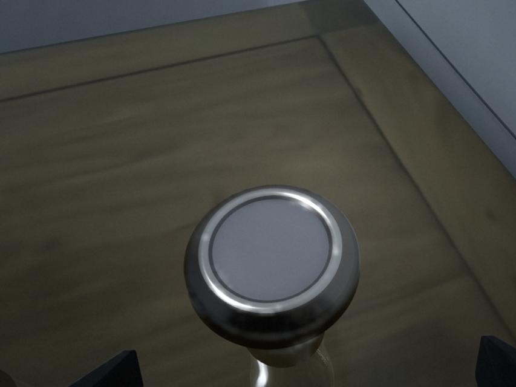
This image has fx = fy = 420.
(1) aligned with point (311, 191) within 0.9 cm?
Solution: nope
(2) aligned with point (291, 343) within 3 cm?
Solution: yep
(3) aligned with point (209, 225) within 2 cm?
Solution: nope
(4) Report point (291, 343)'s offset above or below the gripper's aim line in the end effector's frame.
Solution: down 1.2 cm
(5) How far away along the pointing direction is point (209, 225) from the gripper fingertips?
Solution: 5.0 cm
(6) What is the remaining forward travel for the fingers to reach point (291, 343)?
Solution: 2.1 cm
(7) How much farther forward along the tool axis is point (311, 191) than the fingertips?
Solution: 6.7 cm
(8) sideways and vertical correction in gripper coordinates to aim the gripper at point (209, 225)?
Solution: left 3.5 cm and up 1.5 cm
